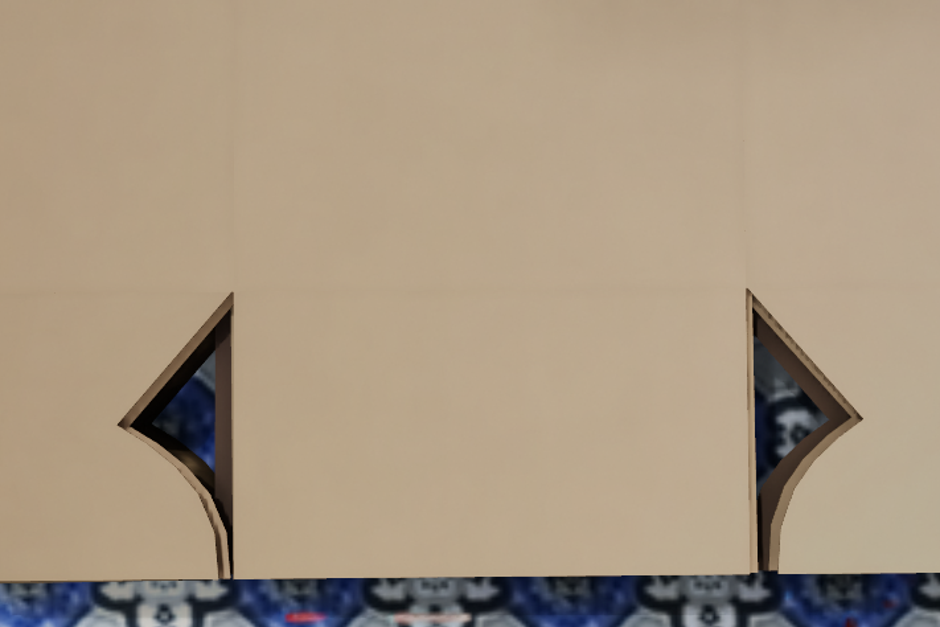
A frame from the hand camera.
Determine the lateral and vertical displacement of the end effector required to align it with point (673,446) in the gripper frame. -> Move the gripper 45 mm right and 48 mm down.
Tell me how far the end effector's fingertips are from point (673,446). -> Something like 174 mm.
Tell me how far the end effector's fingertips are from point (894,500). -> Something like 196 mm.
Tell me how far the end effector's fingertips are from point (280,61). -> Something like 211 mm.
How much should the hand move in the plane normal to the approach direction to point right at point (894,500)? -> The in-plane displacement from the gripper axis to point (894,500) amounts to 101 mm right and 61 mm down.
